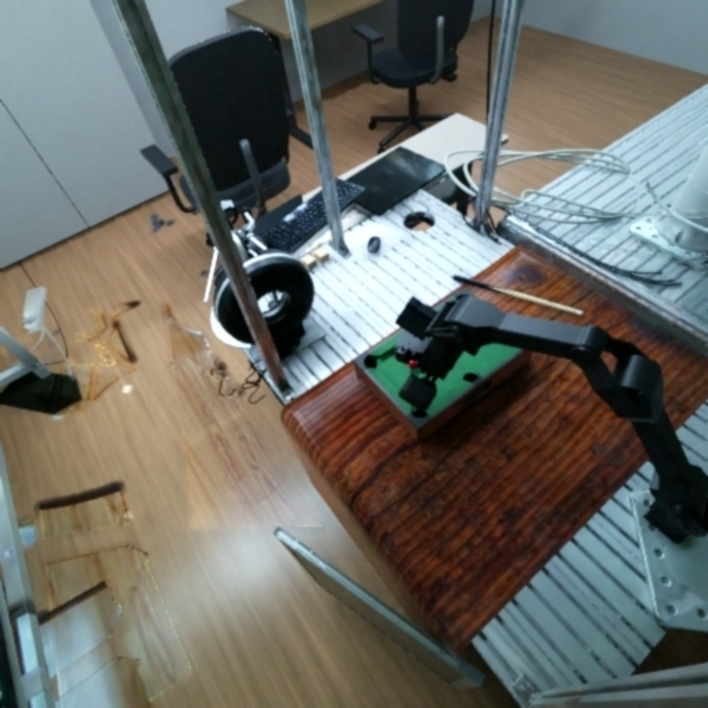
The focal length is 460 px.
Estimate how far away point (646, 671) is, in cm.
129.8
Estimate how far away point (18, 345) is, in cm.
201.7
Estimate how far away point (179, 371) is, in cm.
213.8
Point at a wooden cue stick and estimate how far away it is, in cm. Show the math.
Position in the image: (481, 285)
Edge pixels: (452, 276), (583, 314)
Size in the image = √((583 − 452)² + (314 − 276)²) = 136 px
Real size ≈ 34.3 cm
Depth = focal length × real size / size in the image = 460 × 34.3 / 136 = 116.0 cm
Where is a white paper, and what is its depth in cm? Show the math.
Position in the image: (376, 230)
Edge pixels: (351, 251), (397, 232)
Size in the image = √((397 − 351)² + (251 − 232)²) = 50 px
Real size ≈ 16.1 cm
Depth = focal length × real size / size in the image = 460 × 16.1 / 50 = 148.1 cm
